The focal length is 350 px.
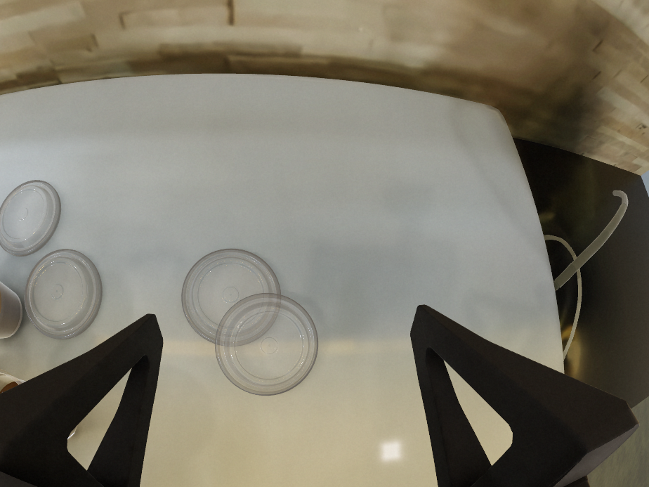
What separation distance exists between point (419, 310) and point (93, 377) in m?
0.10

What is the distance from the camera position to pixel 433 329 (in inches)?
3.92

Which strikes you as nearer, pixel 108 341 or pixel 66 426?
pixel 66 426

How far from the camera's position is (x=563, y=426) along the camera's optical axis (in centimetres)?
4.5

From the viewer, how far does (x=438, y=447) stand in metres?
0.09

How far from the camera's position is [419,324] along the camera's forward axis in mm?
111

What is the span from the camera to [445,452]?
86 mm

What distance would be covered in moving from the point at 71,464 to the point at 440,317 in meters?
0.10

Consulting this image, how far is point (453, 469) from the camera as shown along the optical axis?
8.2 cm

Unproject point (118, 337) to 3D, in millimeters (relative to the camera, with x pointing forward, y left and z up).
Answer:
(83, 58, -27)

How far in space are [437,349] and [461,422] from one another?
0.03m

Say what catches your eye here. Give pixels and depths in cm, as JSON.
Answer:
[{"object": "clear plastic lid", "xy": [239, 347], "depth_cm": 28.2}, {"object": "grey cable", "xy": [559, 280], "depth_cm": 42.4}]

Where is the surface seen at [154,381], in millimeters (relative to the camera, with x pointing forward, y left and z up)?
(100, 56, -47)

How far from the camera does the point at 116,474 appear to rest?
0.07 metres

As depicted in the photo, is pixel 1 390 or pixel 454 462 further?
pixel 1 390

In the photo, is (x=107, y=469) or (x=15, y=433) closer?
(x=15, y=433)

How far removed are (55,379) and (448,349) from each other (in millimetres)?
100

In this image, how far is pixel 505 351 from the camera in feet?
0.25
